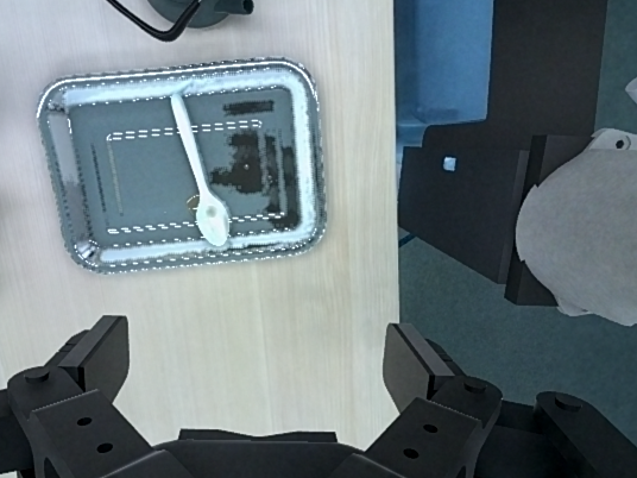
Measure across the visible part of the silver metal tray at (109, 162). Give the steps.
Real size ≈ 25.6 cm
Edge pixels: (50, 178), (321, 153)
Size in the image = sqrt((321 - 50)^2 + (178 - 153)^2) = 272 px
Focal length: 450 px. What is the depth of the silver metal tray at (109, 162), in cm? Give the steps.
Depth = focal length * real size / size in the image = 450 * 25.6 / 272 = 42.4 cm
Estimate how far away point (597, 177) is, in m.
0.388
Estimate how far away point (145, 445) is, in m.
0.073
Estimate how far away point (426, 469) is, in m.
0.070
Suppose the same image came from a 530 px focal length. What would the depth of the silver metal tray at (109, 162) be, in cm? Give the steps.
Depth = focal length * real size / size in the image = 530 * 25.6 / 272 = 49.9 cm
